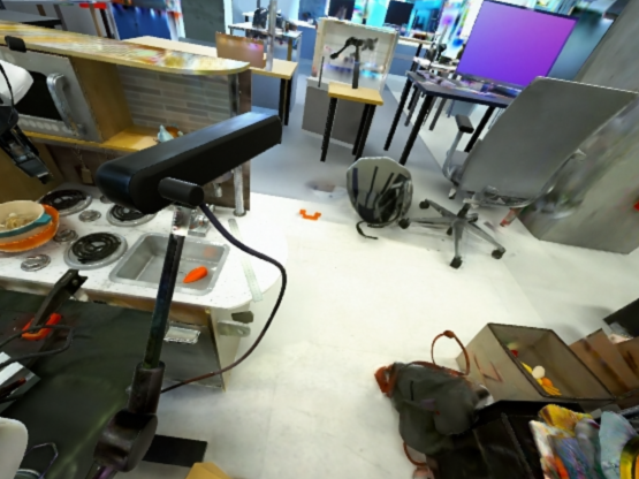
z offset the grey chair seen at column 532, row 145 from the surface at column 47, row 380 - 1.041 m
spatial distance the surface at column 97, row 180 to the surface at column 461, row 381 - 1.037 m
the bag seen at column 456, row 392 depth (from camera) - 0.834 m
viewer distance to the surface at column 510, row 181 - 1.488 m
the surface at column 461, row 381 vs the surface at column 392, row 210 farther - the surface at column 392, row 210
